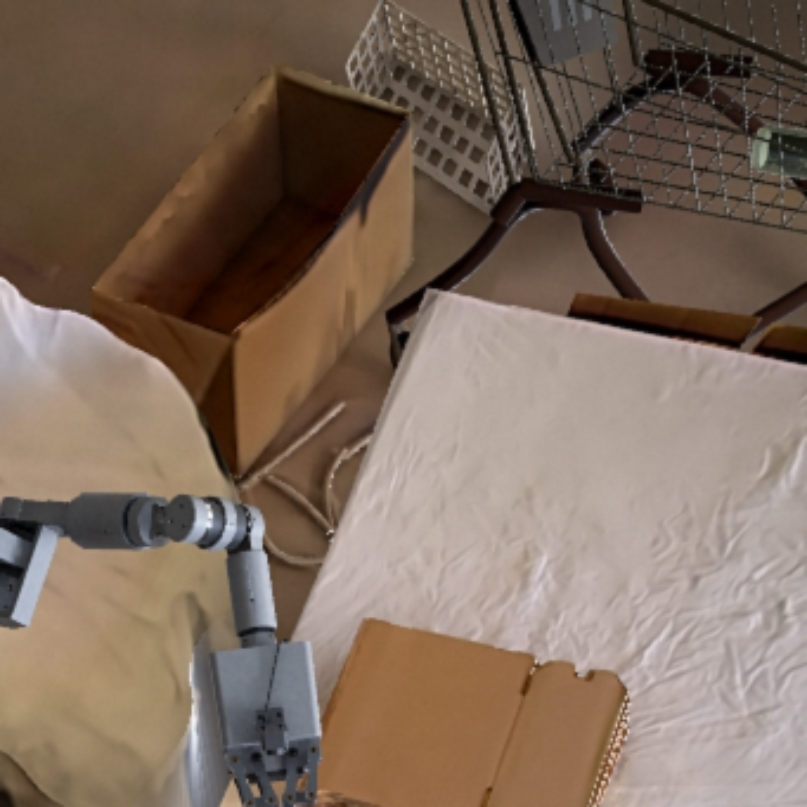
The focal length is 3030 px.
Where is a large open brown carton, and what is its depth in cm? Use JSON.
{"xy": [197, 273], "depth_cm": 466.5}
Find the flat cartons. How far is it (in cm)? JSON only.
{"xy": [550, 741], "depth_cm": 311.4}
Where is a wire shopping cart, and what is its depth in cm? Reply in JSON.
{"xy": [569, 20], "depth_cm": 410.6}
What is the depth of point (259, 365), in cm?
435.8
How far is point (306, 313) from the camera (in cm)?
441.1
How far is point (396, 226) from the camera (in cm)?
461.8
